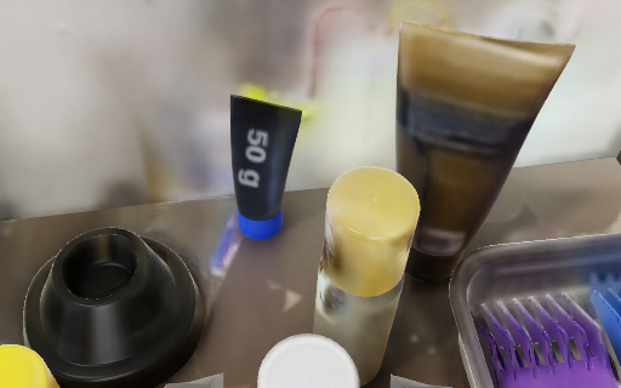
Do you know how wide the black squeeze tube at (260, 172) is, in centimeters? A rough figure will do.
3cm wide.
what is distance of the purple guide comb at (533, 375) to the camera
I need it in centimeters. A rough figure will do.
It's roughly 30cm from the lens.
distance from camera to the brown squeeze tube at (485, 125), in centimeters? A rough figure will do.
28cm from the camera.
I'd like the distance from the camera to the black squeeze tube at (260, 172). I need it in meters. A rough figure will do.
It's about 0.33m away.
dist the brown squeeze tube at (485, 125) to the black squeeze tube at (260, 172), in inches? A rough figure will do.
Just about 4in.
